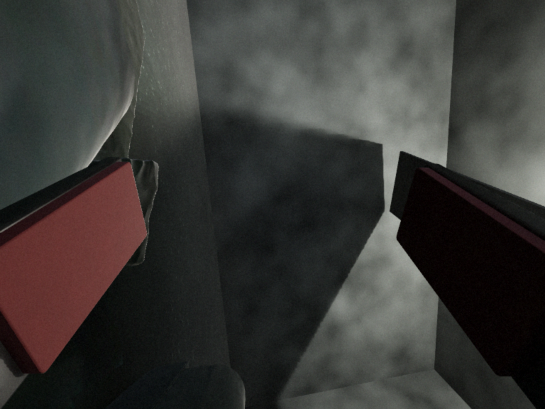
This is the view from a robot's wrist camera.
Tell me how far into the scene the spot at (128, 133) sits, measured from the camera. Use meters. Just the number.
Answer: 0.639
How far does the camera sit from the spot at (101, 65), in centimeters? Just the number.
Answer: 18.7
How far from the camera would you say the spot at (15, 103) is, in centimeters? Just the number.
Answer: 10.8
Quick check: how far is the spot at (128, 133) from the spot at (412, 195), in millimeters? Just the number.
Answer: 707
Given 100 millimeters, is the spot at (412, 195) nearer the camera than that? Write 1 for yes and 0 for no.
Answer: 1
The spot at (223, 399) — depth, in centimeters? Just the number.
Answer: 52.3
